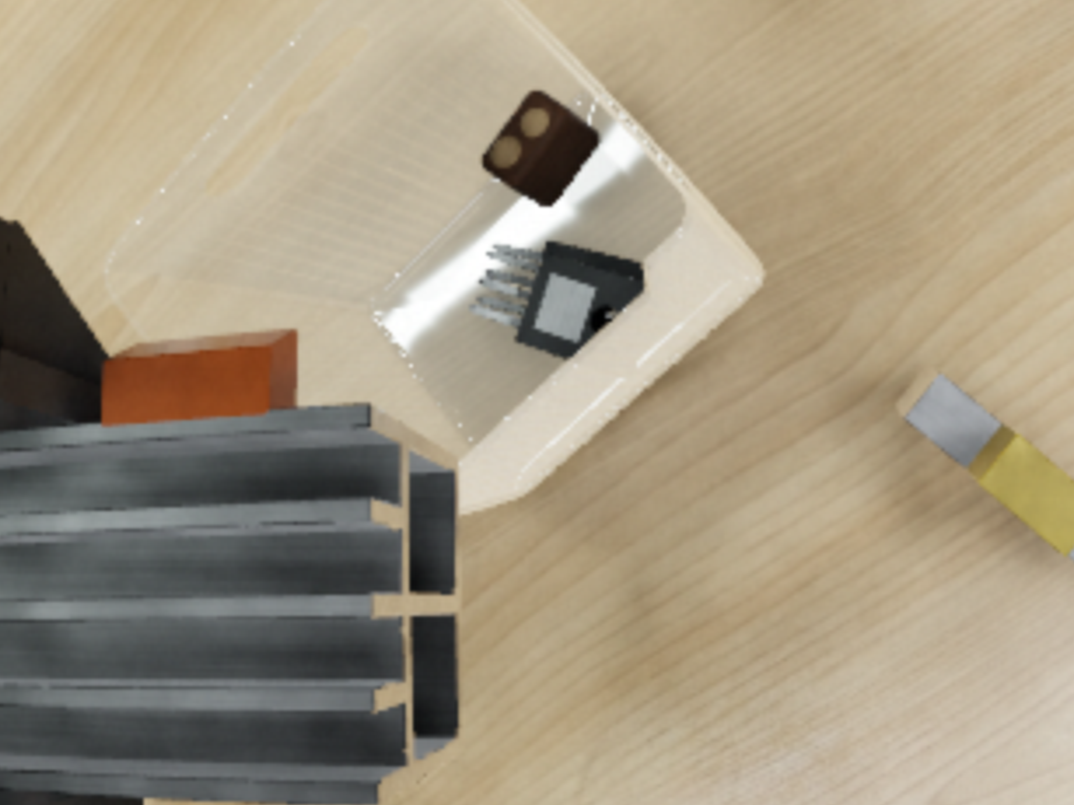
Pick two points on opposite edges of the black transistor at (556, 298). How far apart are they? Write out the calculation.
Physical size: about 2.5 cm
Opposite edges: (540, 349), (569, 259)
Size in pixels = sqrt((569 - 540)^2 + (349 - 259)^2) = 95 px
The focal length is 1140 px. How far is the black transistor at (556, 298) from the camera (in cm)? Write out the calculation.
Depth = focal length * physical size / size in pixels = 1140 * 2.5 / 95 = 30.0 cm
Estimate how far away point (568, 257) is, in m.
0.309
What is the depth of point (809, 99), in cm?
29.7
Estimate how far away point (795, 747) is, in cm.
32.2
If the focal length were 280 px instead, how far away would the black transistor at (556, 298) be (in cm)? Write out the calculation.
Depth = focal length * physical size / size in pixels = 280 * 2.5 / 95 = 7.4 cm
